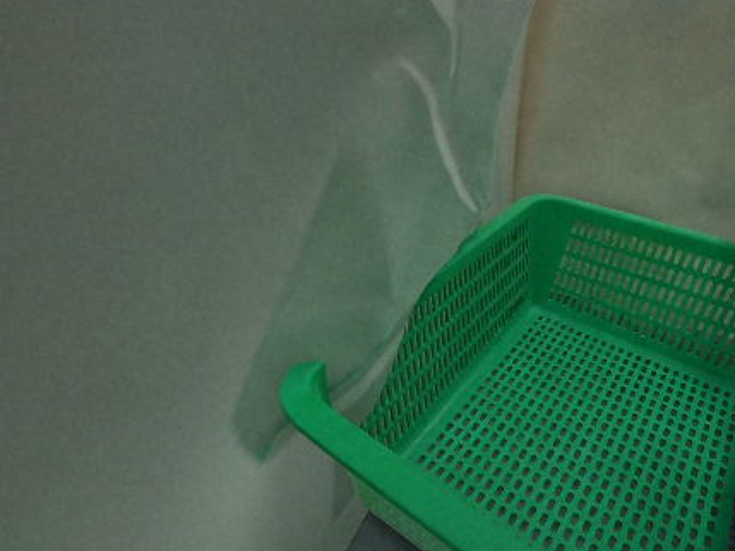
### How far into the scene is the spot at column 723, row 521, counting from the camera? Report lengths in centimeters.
28.1 cm

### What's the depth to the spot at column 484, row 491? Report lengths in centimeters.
29.9 cm

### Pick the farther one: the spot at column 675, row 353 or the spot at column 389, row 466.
the spot at column 675, row 353

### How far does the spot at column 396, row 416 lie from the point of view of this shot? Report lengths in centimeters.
31.4 cm

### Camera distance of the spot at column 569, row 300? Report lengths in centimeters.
44.4 cm

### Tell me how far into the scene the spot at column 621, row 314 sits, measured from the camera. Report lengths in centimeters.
41.8 cm

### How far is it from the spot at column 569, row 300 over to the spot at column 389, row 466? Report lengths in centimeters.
31.2 cm

